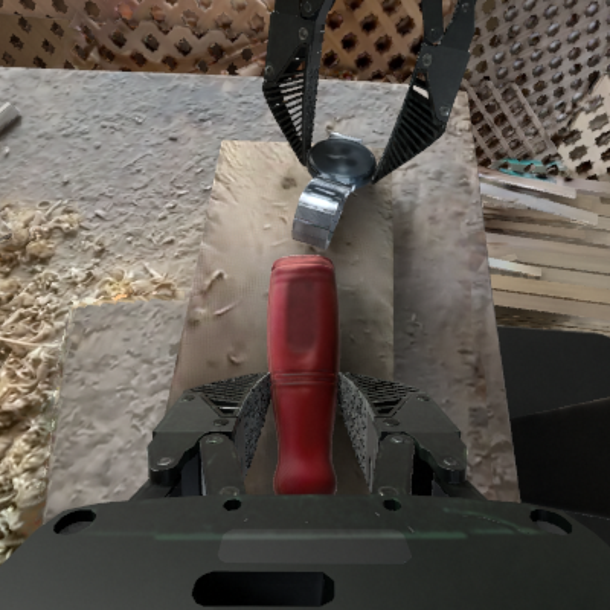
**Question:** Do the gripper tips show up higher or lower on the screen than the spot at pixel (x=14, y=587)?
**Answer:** The gripper tips are higher in the image.

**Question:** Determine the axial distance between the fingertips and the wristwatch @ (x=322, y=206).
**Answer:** 2.2 cm ahead.

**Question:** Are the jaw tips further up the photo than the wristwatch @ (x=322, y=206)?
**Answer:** No.

